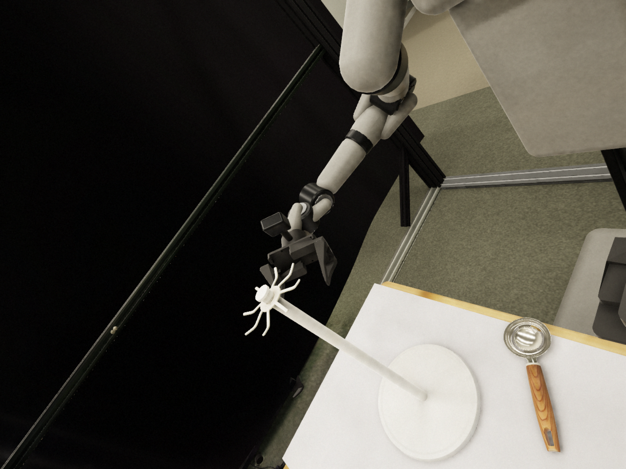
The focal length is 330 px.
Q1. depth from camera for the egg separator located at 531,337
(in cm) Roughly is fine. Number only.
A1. 58

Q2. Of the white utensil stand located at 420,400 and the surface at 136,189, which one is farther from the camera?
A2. surface at 136,189

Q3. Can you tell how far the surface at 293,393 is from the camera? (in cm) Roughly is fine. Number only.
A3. 178

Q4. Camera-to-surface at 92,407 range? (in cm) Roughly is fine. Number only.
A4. 131

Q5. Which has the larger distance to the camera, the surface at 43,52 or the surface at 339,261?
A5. surface at 339,261

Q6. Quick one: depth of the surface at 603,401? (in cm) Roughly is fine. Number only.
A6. 47

